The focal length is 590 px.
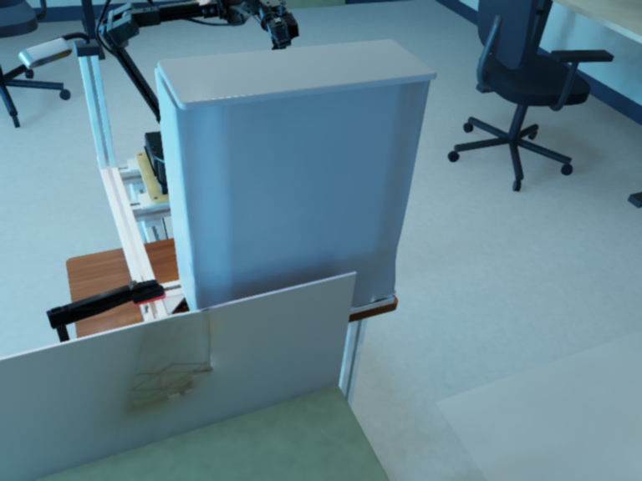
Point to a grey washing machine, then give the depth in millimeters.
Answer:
[326,144], 860 millimeters

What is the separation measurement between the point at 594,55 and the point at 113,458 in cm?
239.8

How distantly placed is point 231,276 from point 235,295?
4.4 cm

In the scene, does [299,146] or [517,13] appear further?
[517,13]

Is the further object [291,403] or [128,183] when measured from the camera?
[128,183]

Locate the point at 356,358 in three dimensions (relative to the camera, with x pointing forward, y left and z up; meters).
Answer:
(1.289, -0.078, -0.261)

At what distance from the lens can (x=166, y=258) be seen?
122.6 centimetres

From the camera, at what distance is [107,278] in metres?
1.17

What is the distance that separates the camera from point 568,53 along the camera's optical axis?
2462 mm

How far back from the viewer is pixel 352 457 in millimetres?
1071

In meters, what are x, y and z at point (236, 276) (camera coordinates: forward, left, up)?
(0.947, 0.136, -0.059)

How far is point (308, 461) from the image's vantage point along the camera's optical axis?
3.472ft

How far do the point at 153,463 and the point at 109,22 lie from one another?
0.80 metres

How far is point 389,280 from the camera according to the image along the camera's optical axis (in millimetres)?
1109

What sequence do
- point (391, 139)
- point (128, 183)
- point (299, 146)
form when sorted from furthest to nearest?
1. point (128, 183)
2. point (391, 139)
3. point (299, 146)

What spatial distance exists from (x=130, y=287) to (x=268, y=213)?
33.1 cm

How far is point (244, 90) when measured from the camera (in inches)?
30.36

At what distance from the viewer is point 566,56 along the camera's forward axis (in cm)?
243.8
